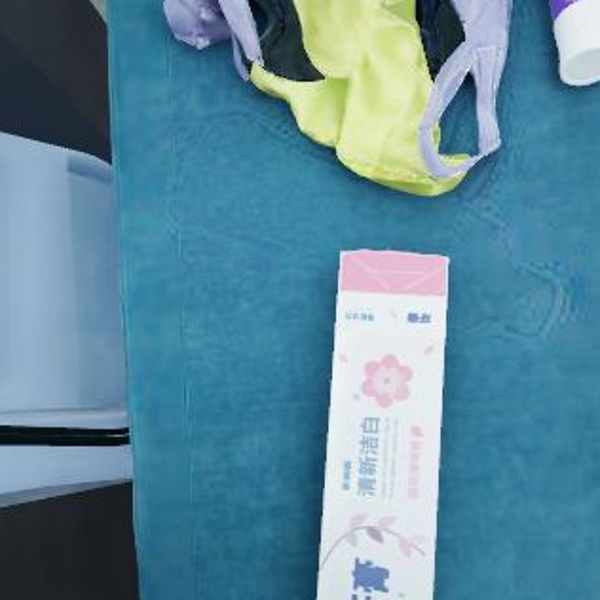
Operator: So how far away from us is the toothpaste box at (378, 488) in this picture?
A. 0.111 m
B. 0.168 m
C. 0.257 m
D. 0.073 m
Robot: C
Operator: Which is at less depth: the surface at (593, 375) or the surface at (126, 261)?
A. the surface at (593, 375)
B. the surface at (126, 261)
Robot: A
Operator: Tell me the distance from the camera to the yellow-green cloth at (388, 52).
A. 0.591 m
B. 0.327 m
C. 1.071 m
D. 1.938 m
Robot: B
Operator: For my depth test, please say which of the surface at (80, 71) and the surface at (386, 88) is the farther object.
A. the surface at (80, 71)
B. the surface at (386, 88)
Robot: A
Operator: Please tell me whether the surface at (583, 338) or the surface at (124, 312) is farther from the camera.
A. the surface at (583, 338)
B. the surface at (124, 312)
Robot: B
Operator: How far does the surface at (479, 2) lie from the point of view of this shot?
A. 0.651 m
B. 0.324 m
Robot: B
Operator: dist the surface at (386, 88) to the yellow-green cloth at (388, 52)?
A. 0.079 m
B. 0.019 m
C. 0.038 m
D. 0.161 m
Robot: B
